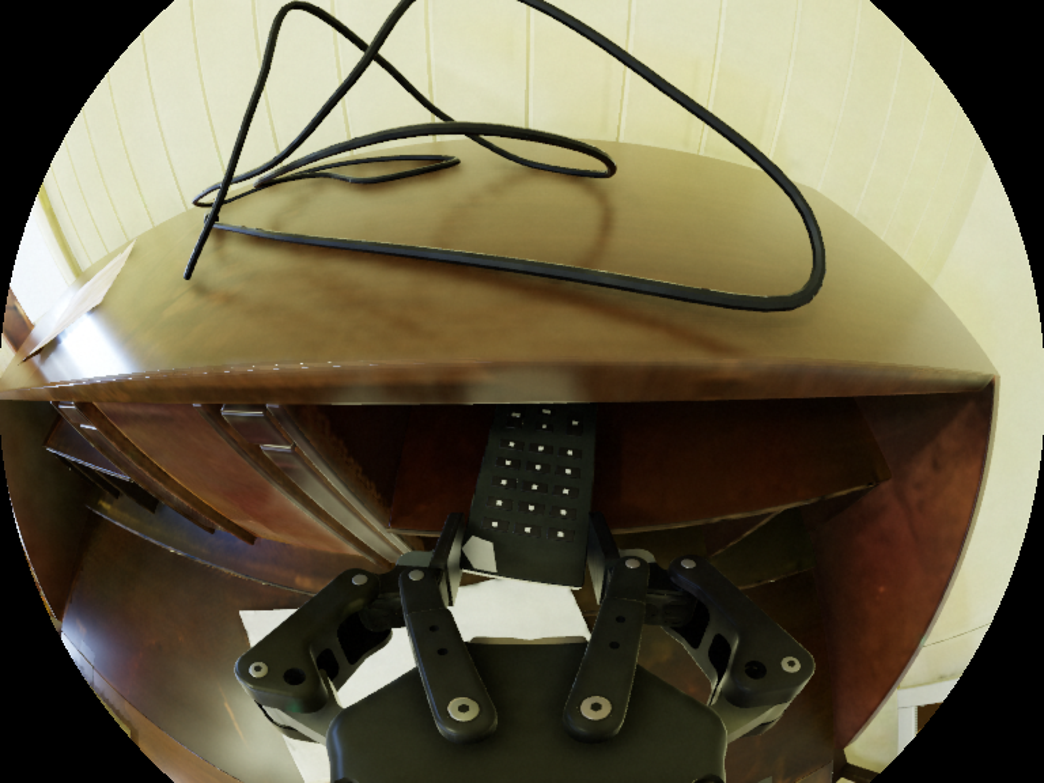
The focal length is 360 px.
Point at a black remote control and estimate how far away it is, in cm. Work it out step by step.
Pixel: (530, 442)
Edge pixels: (475, 485), (592, 496)
Span in the image = sqrt((592 - 475)^2 + (496 - 485)^2) = 118 px
Real span: about 5.1 cm
Depth = focal length * real span / span in the image = 360 * 5.1 / 118 = 15.6 cm
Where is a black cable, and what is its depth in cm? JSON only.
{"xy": [405, 131], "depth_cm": 8.2}
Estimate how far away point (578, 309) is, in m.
0.085
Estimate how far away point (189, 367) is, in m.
0.075
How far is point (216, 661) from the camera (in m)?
0.180
